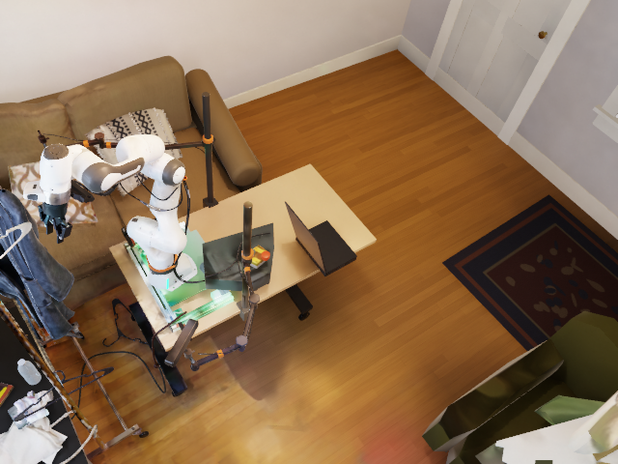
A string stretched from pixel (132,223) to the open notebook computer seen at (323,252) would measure 0.95 metres.
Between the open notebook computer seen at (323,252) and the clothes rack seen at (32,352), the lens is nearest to the clothes rack.
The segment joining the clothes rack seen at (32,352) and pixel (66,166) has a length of 0.61 metres.
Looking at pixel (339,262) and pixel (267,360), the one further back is pixel (267,360).
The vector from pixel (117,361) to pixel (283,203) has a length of 1.29 metres.
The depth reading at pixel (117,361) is 3.03 metres.
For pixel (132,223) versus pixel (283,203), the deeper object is pixel (283,203).
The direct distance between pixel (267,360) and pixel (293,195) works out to 0.97 metres.
